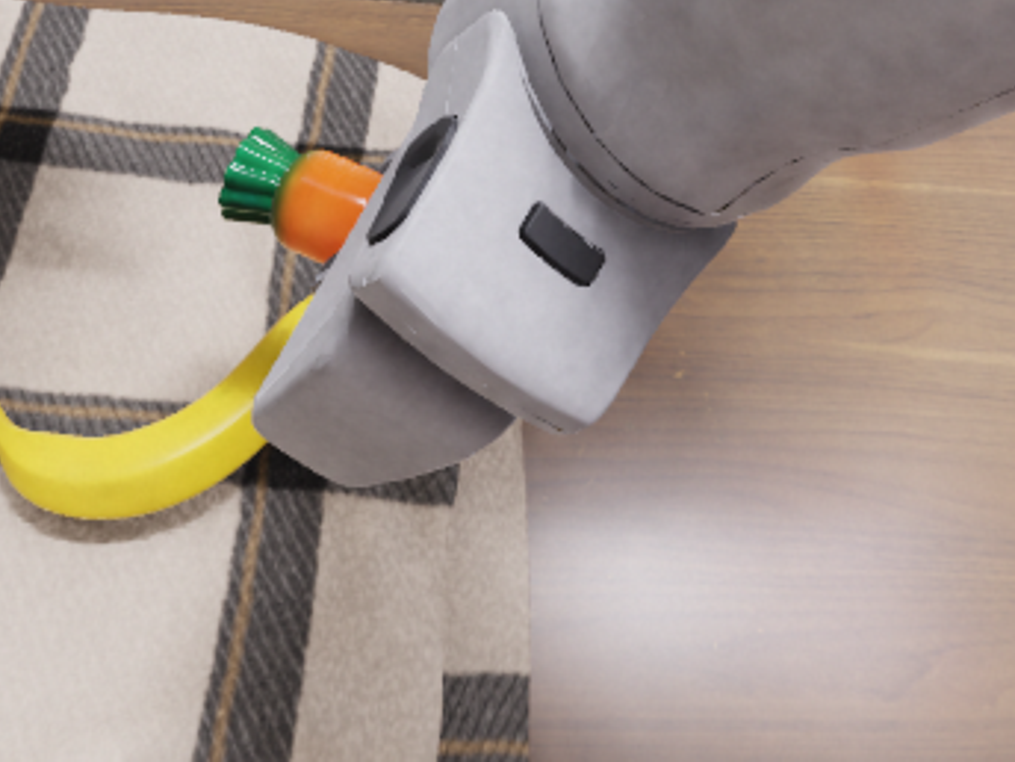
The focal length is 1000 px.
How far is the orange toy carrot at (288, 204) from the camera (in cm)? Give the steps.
Physical size: about 3.3 cm
Edge pixels: (274, 236), (313, 150)
Size in pixels = sqrt((313 - 274)^2 + (236 - 150)^2) = 94 px
Depth = focal length * physical size / size in pixels = 1000 * 3.3 / 94 = 35.1 cm
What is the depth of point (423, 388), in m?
0.232
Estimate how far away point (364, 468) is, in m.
0.260
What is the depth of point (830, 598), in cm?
45.2
